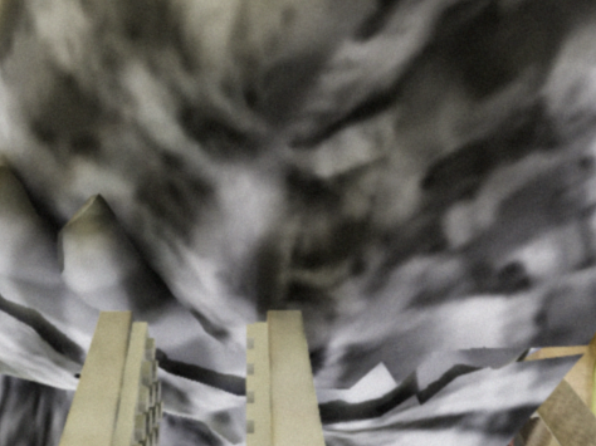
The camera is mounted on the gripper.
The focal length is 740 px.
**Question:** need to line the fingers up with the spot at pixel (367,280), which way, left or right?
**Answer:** right

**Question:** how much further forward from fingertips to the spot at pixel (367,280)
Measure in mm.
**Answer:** 12 millimetres

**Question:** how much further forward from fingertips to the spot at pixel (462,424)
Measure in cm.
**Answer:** 1.7 centimetres

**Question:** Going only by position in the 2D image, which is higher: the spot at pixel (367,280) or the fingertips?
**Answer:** the spot at pixel (367,280)

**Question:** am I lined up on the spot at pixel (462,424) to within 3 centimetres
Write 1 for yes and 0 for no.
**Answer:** 0

